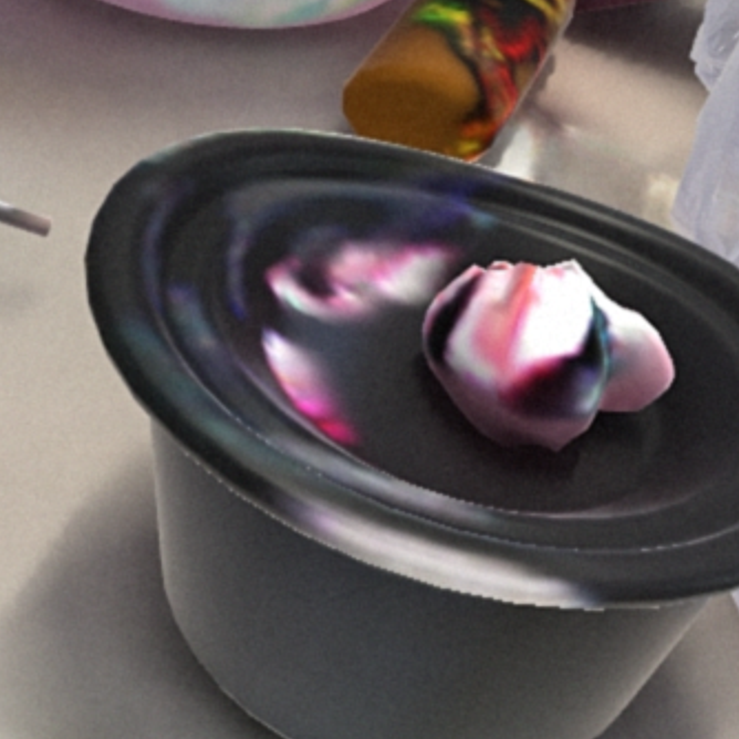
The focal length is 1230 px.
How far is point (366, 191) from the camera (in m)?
0.222
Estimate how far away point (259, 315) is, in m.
0.191
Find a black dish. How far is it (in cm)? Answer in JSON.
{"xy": [242, 346], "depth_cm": 17.7}
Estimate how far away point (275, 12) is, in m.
0.369
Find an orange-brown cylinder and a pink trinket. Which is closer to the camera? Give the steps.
Orange-brown cylinder: pixel (448, 87), depth ~ 32.4 cm
Pink trinket: pixel (525, 383), depth ~ 18.0 cm
Compare the depths: 18.0 < 32.4
Answer: pink trinket
